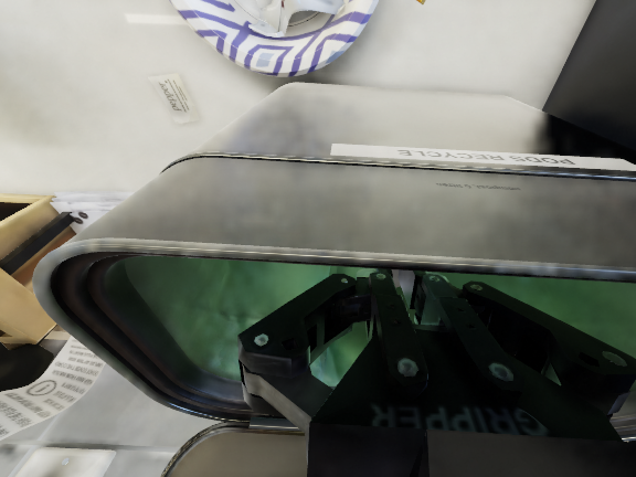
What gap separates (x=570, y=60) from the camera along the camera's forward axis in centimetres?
17.2

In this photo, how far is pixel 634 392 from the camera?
4.13 inches

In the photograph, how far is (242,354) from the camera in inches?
3.24

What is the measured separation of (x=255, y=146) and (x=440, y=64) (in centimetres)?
18.8

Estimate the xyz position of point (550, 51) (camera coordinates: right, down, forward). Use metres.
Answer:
(0.184, -0.147, 0.175)

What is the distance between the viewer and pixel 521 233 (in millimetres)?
54

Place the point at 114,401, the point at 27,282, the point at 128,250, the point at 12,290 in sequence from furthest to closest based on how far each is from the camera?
the point at 27,282 → the point at 114,401 → the point at 12,290 → the point at 128,250

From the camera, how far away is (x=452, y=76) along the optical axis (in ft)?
0.64

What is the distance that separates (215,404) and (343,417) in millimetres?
97

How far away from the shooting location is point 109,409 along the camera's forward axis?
0.937ft

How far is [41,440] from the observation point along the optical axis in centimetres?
27.1

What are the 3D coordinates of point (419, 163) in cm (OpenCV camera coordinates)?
(3.6, -2.6, 8.3)

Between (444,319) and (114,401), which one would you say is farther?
(114,401)

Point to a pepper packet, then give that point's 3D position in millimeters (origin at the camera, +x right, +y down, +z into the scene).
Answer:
(187,114), at (-117, -116, 250)

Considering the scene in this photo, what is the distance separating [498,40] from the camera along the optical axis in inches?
6.96

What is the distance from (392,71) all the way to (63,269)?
23.4 cm

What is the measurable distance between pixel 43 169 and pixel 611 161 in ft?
1.56

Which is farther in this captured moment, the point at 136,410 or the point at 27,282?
the point at 27,282
